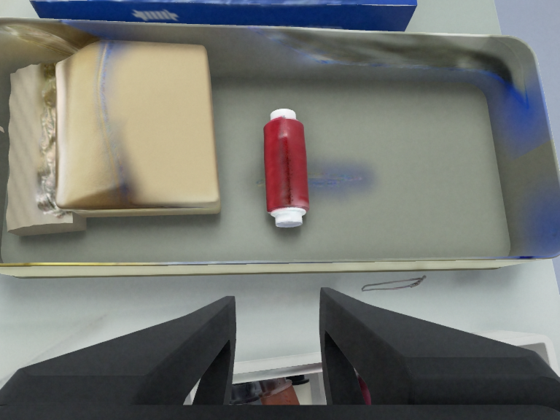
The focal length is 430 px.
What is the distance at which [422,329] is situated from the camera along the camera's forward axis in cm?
6.9

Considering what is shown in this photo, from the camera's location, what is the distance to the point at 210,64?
0.737ft

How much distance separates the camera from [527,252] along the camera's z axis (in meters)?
0.210

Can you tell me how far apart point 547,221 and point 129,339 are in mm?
197

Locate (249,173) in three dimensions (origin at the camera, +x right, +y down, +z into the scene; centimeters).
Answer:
(-1.6, -1.9, 22.5)

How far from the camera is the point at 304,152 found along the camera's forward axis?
213mm

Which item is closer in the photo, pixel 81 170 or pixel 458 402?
pixel 458 402

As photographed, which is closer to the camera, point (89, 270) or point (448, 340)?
point (448, 340)

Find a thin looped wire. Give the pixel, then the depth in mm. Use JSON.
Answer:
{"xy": [421, 280], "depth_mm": 220}

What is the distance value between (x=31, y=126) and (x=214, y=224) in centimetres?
9.6

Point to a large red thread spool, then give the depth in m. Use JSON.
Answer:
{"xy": [290, 141], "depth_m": 0.209}

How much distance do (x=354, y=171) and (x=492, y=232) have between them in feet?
0.263

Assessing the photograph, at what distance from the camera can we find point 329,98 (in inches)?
9.41

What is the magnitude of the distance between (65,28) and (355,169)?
15.4 cm

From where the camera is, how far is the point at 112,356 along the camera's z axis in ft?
0.206

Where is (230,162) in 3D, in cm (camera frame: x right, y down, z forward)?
(-2.6, -2.5, 22.6)

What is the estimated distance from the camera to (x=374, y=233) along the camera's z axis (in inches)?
8.80

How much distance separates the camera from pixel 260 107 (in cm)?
23.4

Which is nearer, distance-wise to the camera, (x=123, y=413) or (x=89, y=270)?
(x=123, y=413)
